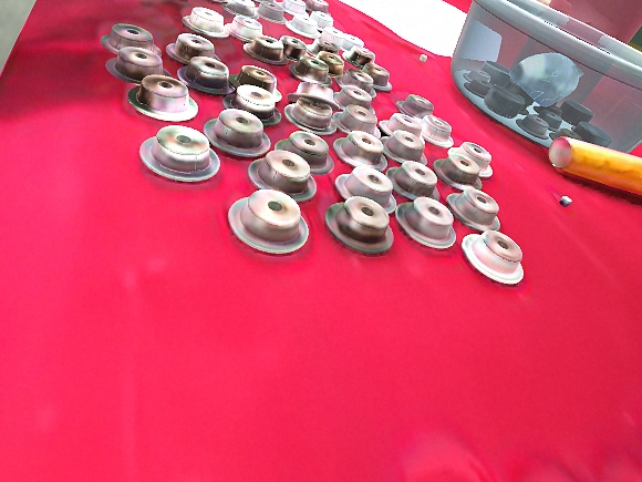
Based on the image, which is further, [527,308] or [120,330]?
[527,308]

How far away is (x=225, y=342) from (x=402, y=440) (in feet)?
0.198

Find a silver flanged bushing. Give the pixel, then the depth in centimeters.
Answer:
(363,217), 18.9 centimeters

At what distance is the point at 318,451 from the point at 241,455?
0.068ft

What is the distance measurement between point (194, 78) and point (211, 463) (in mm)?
206

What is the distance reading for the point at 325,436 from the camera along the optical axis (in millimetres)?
122

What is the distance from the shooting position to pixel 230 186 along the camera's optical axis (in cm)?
19.1

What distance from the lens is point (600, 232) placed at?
29.2 cm

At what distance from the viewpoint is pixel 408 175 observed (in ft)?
0.768

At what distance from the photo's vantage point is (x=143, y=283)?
0.457ft

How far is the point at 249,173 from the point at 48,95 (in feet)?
0.311

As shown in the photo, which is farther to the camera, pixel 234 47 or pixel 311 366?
pixel 234 47

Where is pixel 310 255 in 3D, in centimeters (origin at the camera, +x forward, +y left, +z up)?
(17.6, 0.4, -0.6)

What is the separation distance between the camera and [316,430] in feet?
0.402

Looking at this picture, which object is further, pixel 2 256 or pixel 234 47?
pixel 234 47

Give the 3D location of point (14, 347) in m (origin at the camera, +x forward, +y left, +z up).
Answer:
(0.112, 0.078, -0.027)

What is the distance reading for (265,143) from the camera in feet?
0.728

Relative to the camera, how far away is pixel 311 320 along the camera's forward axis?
15.1 centimetres
